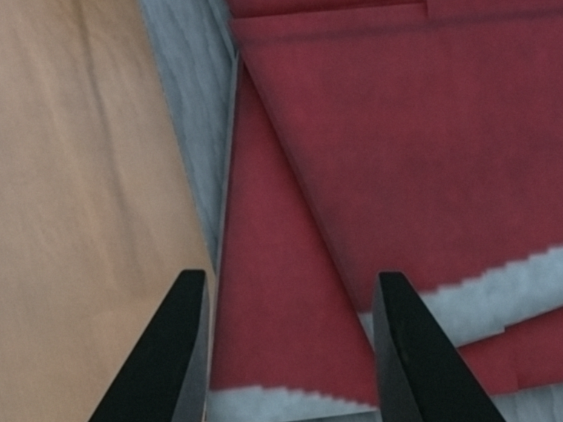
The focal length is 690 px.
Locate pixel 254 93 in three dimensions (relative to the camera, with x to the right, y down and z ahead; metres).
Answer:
(-0.006, -0.026, 0.154)

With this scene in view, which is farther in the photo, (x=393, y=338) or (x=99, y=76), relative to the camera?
(x=99, y=76)

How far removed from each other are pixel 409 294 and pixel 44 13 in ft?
0.610

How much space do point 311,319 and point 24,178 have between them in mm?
130

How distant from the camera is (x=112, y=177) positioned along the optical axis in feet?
0.783

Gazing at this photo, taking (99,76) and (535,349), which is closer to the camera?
(535,349)

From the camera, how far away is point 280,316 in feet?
0.511

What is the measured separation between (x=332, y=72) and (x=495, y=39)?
0.036 metres

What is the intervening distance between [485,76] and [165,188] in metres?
0.125

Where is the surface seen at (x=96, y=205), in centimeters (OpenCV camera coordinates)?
(-6.4, -0.2, 23.8)

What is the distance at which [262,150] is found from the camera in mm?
155

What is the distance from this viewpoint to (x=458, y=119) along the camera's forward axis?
0.497 feet

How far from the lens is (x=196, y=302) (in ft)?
0.343

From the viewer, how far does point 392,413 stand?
4.07 inches

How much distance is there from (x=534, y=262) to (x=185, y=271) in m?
0.084

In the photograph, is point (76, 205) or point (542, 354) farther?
point (76, 205)

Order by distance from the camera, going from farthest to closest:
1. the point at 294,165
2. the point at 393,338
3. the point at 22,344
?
the point at 22,344 → the point at 294,165 → the point at 393,338

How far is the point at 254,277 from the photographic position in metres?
0.155

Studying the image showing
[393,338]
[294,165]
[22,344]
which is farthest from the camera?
[22,344]

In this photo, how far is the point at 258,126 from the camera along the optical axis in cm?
15.4

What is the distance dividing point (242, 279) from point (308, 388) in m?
0.029

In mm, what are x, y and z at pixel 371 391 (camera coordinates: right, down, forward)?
(21, 41, 157)

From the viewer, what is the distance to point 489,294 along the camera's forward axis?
153 millimetres
